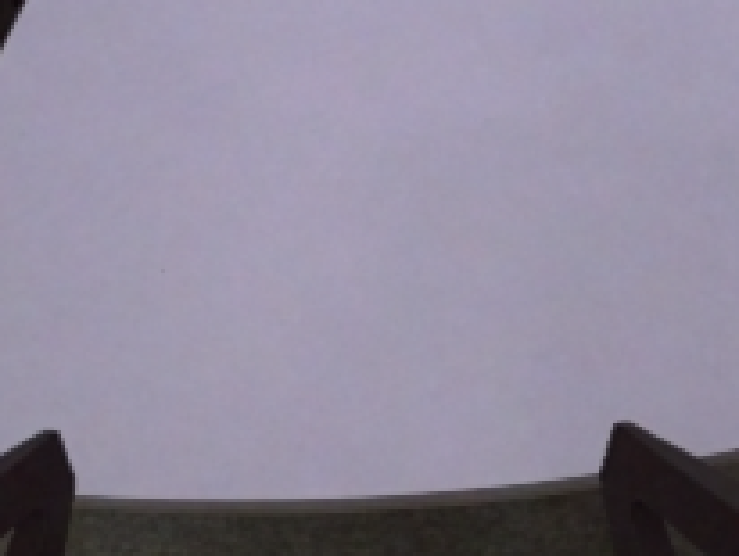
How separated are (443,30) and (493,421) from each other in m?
0.204

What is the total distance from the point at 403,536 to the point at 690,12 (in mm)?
700

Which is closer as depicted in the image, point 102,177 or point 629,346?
point 629,346

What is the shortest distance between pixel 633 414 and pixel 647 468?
0.127 meters

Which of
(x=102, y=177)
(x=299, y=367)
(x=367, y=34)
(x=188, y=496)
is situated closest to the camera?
(x=188, y=496)

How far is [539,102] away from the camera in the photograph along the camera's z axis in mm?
287

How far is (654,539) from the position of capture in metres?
0.097

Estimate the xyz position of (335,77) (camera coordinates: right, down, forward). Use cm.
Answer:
(-1.6, -9.9, 30.8)

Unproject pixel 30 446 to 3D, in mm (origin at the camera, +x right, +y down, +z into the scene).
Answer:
(-55, 29, 94)

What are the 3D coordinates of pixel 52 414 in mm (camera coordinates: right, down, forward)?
(-126, 56, 234)

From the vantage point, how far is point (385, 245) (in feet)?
0.842

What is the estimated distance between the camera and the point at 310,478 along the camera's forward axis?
21.4 centimetres

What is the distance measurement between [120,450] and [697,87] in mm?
306

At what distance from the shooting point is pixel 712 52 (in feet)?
0.965

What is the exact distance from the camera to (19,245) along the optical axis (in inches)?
10.94

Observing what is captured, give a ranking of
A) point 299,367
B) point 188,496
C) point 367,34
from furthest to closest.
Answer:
point 367,34 → point 299,367 → point 188,496

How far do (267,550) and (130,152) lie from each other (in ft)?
2.170

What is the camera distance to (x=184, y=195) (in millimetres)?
281

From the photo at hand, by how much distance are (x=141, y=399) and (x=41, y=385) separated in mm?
48

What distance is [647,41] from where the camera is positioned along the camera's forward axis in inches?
11.87

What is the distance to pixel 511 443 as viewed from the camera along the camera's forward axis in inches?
8.37

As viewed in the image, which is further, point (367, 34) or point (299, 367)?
point (367, 34)
